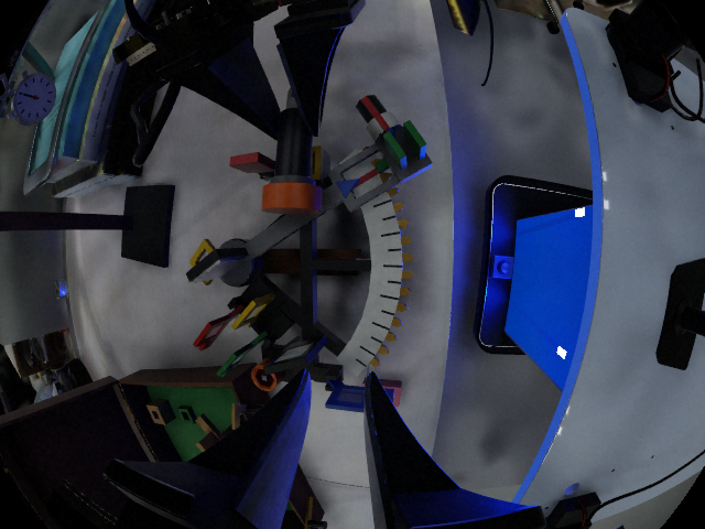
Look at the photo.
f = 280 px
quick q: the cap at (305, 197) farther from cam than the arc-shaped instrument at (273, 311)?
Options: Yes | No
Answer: No
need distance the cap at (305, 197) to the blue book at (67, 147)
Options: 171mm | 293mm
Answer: 293mm
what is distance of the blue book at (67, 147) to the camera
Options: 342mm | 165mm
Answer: 165mm
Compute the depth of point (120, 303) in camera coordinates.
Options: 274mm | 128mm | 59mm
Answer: 274mm
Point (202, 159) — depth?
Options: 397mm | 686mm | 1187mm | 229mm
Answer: 229mm
